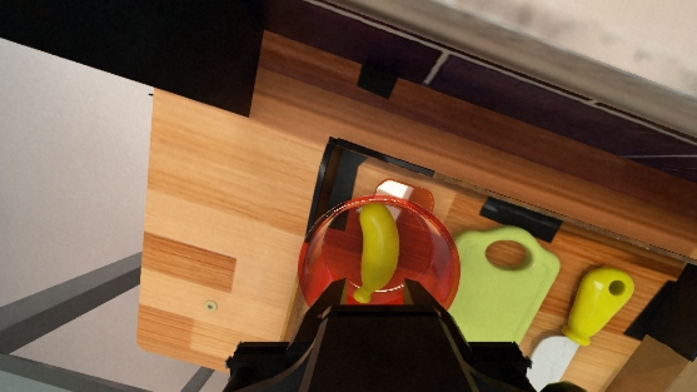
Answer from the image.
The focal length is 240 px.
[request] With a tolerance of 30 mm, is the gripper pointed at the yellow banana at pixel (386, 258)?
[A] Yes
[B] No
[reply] A
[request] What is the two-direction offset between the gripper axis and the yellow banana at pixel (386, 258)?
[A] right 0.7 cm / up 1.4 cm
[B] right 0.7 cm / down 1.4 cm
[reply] A
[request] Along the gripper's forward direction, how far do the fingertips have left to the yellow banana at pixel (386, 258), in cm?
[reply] 2.5 cm.
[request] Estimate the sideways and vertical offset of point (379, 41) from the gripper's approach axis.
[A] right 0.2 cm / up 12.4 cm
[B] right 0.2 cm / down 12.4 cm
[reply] A
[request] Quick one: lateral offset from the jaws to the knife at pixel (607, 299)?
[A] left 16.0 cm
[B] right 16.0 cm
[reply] B
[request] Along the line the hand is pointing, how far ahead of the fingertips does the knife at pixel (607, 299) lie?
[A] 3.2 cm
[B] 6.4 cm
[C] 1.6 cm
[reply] A
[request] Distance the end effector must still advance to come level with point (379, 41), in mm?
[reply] 9 mm.
